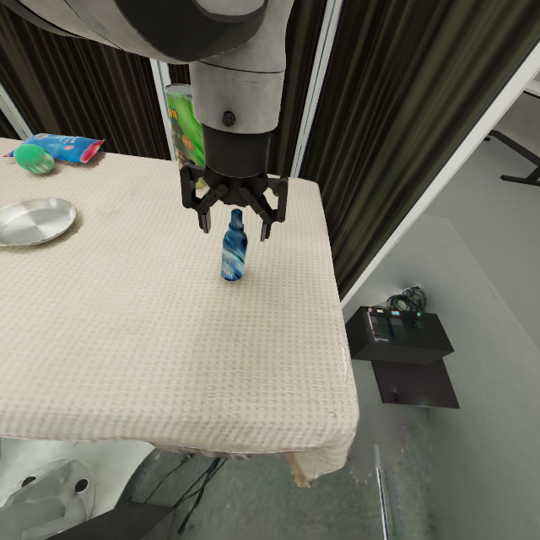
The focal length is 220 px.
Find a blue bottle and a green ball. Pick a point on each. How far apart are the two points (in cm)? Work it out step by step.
Blue bottle: pixel (234, 261), depth ~ 37.6 cm
Green ball: pixel (33, 163), depth ~ 51.0 cm
Difference across the image ~ 52.8 cm
Depth difference = 51.0 - 37.6 = 13.4 cm
Straight-line distance = sqrt(difference across the image**2 + depth difference**2) = sqrt(52.8**2 + 13.4**2) = 54.5 cm
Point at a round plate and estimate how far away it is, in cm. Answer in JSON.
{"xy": [53, 212], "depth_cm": 46.8}
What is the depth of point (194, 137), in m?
0.495
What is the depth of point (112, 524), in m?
0.491
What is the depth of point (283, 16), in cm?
17.3
